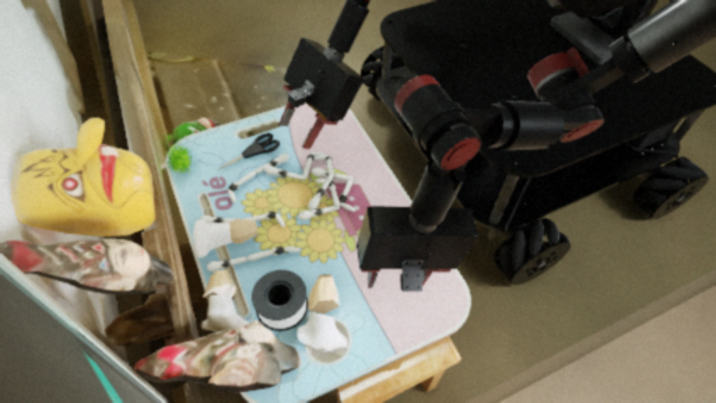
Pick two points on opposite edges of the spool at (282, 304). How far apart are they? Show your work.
Real size ~ 9.5 cm
Edge pixels: (271, 271), (290, 328)
Size in the image = sqrt((290 - 271)**2 + (328 - 271)**2) = 60 px
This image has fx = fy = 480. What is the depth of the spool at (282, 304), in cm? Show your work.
Distance from the camera = focal length * real size / size in the image = 480 * 9.5 / 60 = 76.0 cm
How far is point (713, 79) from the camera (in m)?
1.01
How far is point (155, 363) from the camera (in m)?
0.66
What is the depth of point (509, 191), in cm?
90.2
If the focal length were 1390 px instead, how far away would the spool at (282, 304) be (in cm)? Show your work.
Distance from the camera = focal length * real size / size in the image = 1390 * 9.5 / 60 = 220.1 cm
